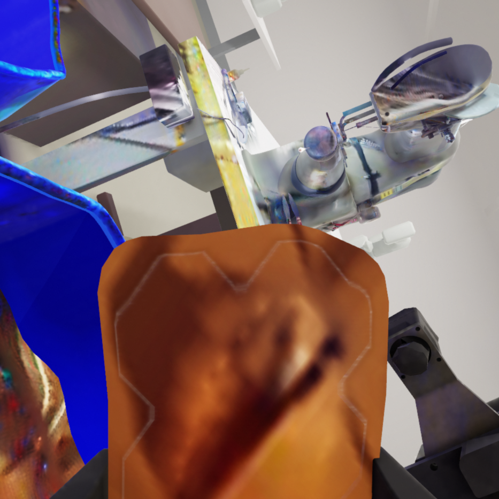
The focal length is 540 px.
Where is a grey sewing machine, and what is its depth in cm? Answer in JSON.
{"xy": [419, 110], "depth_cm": 85.1}
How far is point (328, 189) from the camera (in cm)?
106.9
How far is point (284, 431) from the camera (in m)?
0.09
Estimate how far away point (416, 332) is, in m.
0.28
